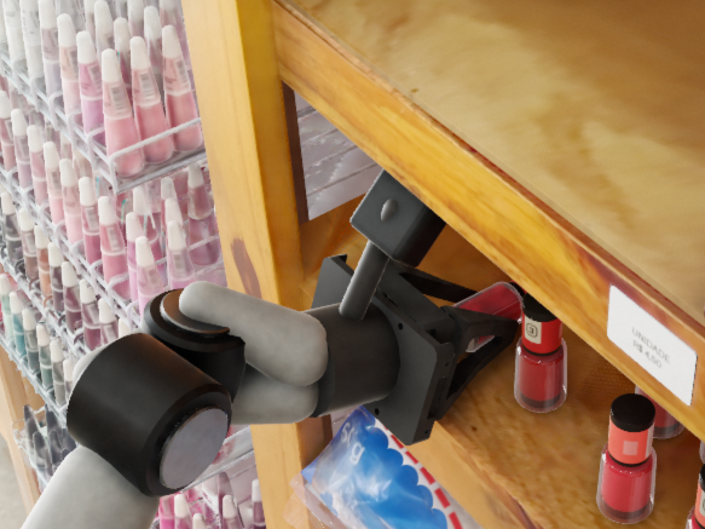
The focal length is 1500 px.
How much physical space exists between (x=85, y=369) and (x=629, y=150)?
276 millimetres

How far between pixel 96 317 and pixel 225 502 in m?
0.187

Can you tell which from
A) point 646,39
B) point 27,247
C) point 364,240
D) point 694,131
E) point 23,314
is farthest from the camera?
point 23,314

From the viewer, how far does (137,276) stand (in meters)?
1.055

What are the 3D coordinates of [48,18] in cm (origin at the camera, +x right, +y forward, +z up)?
(-20.2, 99.4, 16.3)

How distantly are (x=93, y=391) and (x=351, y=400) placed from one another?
15.0cm

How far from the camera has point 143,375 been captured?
0.712 metres

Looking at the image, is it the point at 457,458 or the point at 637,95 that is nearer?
the point at 637,95

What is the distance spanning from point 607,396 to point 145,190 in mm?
426

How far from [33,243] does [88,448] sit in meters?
0.611

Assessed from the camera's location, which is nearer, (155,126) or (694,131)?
(694,131)

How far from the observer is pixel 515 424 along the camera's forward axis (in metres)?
0.844

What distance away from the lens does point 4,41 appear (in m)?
1.073

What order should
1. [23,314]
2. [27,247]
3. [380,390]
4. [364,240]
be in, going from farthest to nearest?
[23,314], [27,247], [364,240], [380,390]

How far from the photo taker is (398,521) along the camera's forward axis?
3.140 feet

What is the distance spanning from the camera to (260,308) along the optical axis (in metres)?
0.773

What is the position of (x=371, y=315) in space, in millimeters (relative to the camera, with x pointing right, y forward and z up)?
(10, 809, -27)

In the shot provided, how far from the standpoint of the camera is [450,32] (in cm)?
76.1

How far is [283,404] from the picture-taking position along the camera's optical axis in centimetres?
78.6

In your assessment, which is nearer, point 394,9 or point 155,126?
point 394,9

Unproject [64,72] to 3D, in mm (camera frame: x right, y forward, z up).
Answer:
(-191, 991, 128)

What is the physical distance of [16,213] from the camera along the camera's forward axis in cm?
132.4

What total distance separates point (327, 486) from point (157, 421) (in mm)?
338
